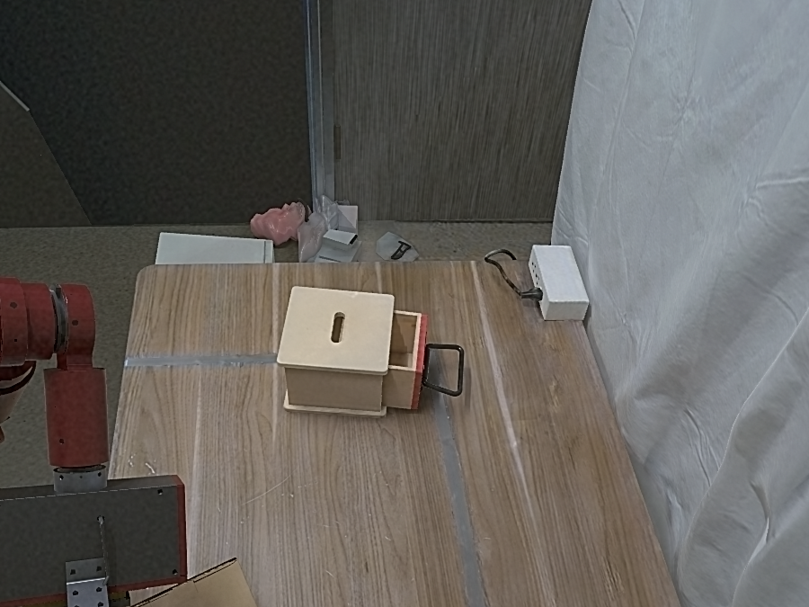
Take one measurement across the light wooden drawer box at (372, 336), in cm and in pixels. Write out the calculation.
Actual span ≈ 18.3 cm
Endpoints: (366, 417), (376, 293)
Span in pixels = √((376 − 366)² + (417 − 293)²) = 124 px
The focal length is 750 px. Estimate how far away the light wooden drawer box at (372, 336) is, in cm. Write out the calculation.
Distance = focal length × actual span ÷ span in pixels = 750 × 18.3 ÷ 124 = 110.7 cm
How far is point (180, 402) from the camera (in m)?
1.087
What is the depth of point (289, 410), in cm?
109.4
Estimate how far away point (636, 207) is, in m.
1.054
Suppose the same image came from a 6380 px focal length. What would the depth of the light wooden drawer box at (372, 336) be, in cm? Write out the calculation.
Distance = focal length × actual span ÷ span in pixels = 6380 × 18.3 ÷ 124 = 941.6 cm
